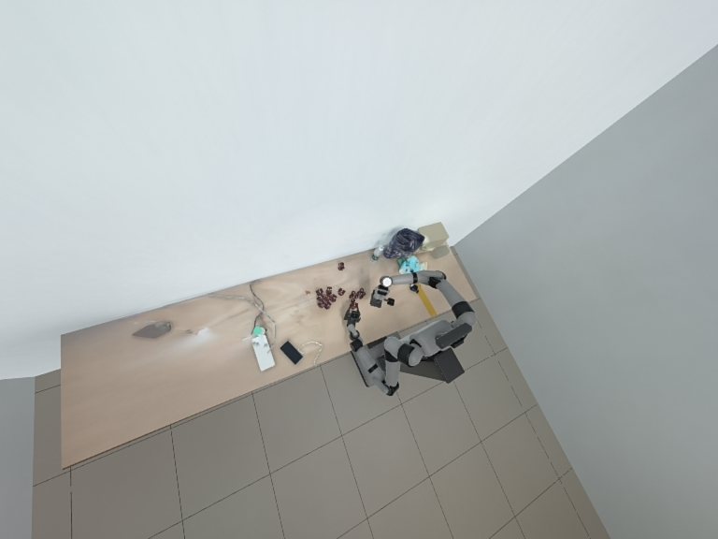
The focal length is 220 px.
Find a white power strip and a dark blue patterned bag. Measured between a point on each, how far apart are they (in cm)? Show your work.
White power strip: at (263, 355), depth: about 134.2 cm
Dark blue patterned bag: at (406, 239), depth: about 168.9 cm
Offset in the image plane: about 120.1 cm
Depth offset = 168.9 - 134.2 = 34.7 cm
Straight-line distance = sqrt(offset in the image plane^2 + depth offset^2) = sqrt(120.1^2 + 34.7^2) = 125.0 cm
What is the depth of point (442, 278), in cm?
119.5
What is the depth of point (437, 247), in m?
1.753
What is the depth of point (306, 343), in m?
1.426
